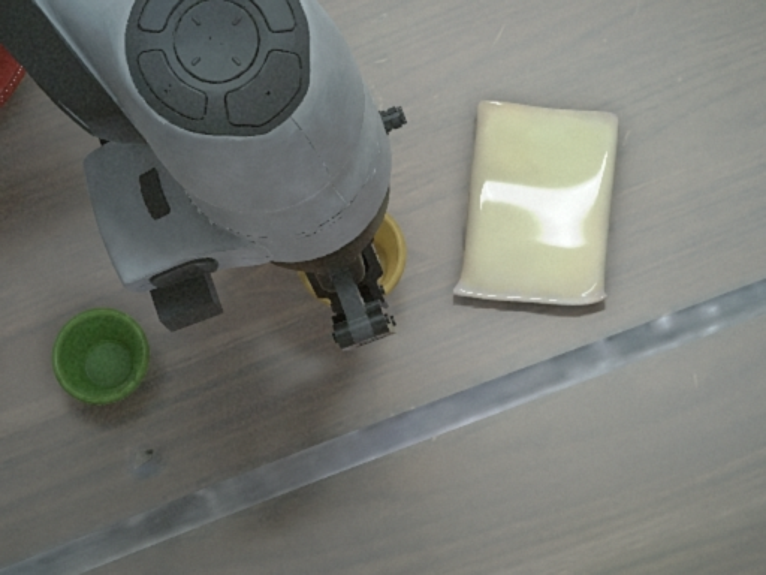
Query: The green stacking cup at (87, 357) width in m? Tell me briefly.
Result: The green stacking cup at (87, 357) measures 0.05 meters across.
